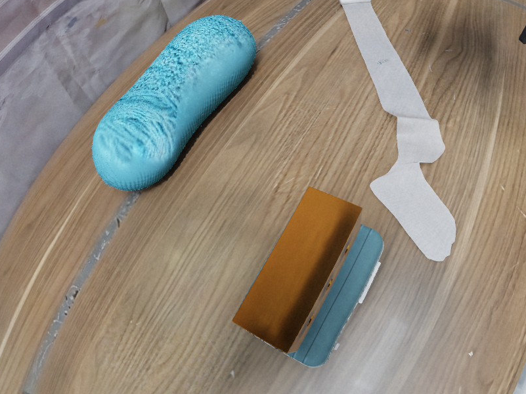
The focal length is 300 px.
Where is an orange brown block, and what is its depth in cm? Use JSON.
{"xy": [311, 260], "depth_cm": 18.4}
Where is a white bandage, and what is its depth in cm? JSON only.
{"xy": [407, 102], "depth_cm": 32.5}
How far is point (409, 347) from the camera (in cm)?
21.9
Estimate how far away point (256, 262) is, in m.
0.279
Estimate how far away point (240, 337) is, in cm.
25.0
